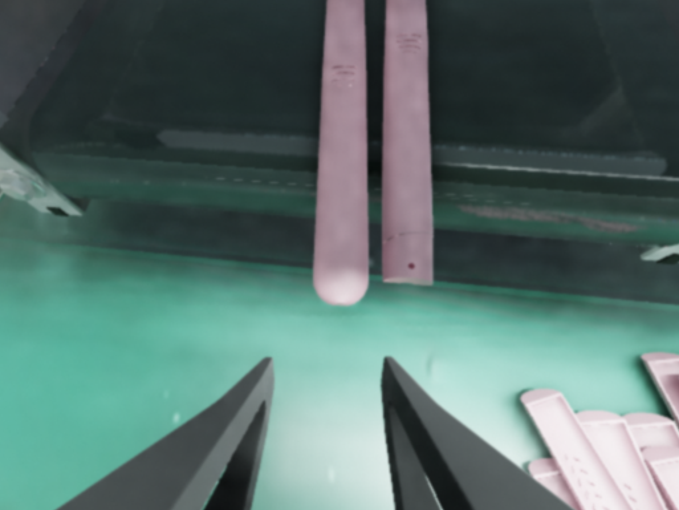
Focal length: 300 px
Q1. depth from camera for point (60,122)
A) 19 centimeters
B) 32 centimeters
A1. A

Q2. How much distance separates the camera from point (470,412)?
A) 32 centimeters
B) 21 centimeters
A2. B

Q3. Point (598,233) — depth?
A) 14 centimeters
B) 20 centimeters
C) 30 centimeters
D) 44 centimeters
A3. B

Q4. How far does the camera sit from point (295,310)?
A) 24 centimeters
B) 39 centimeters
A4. A

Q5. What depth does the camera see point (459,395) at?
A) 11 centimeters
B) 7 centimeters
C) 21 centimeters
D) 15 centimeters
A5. C

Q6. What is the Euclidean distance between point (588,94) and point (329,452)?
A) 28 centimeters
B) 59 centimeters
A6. A

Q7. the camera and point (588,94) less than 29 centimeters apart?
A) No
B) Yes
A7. B

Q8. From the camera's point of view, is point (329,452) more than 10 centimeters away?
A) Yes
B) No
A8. A

